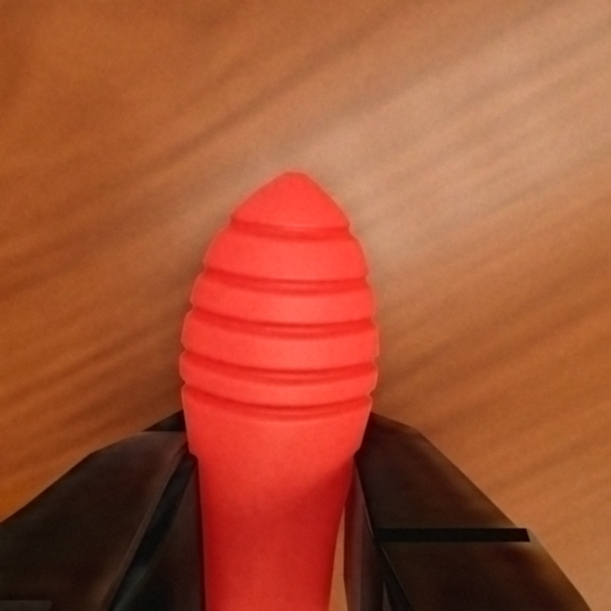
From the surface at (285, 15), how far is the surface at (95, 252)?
About 6.2 cm.
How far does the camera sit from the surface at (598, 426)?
About 10.6 cm.
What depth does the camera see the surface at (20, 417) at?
About 10.5 cm.
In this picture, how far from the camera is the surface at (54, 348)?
About 10.2 cm.
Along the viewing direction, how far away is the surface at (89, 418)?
About 10.6 cm.
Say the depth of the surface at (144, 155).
About 9.4 cm.
